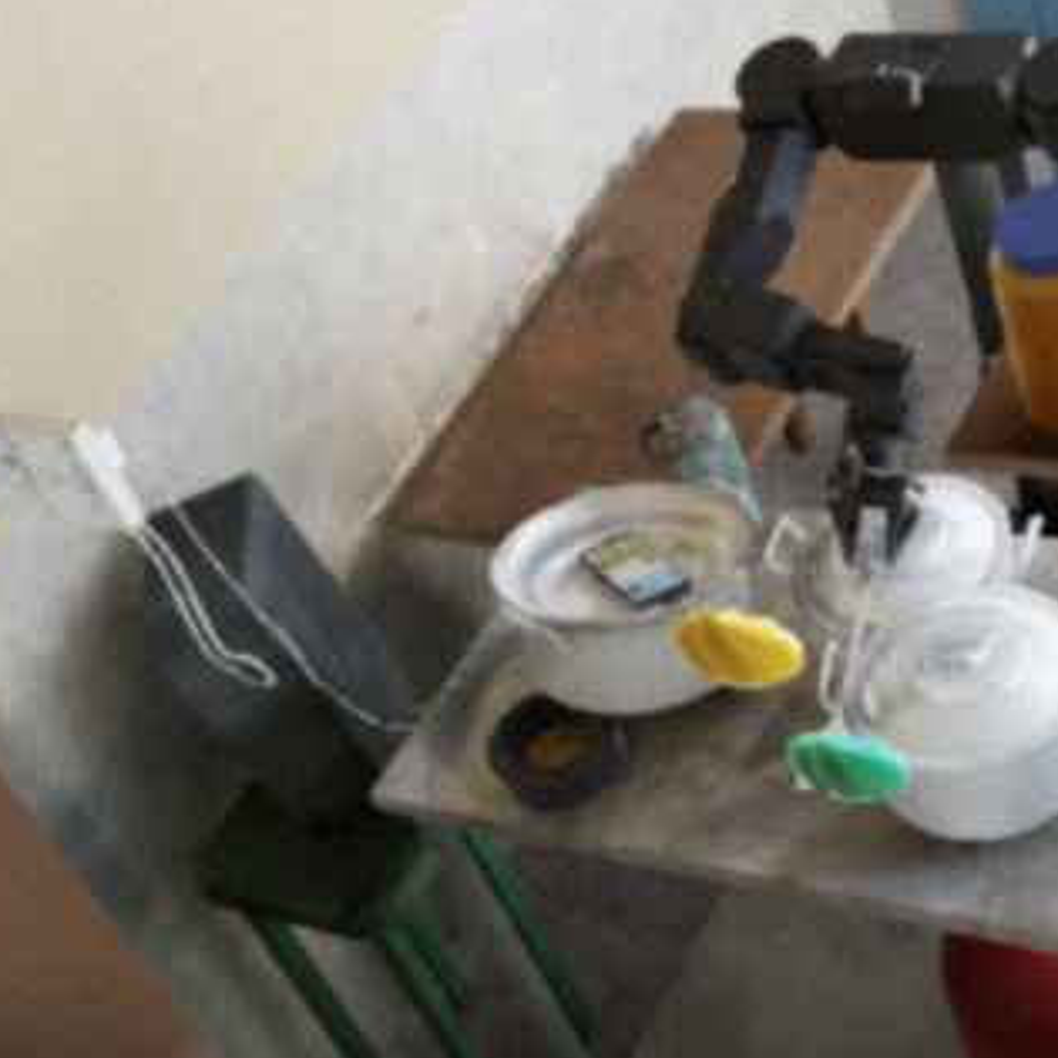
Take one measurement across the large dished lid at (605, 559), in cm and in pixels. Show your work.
Actual span ≈ 33.7 cm
Opposite edges: (494, 587), (755, 522)
Apparent span = √((755 − 494)² + (587 − 522)²) = 269 px
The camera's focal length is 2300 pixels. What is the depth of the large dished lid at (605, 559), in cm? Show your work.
Depth = focal length × actual span ÷ apparent span = 2300 × 33.7 ÷ 269 = 288.1 cm
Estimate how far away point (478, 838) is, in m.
3.434
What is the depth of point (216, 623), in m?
3.000
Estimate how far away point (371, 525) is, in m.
3.674
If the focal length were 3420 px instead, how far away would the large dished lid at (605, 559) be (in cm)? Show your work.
Depth = focal length × actual span ÷ apparent span = 3420 × 33.7 ÷ 269 = 428.5 cm
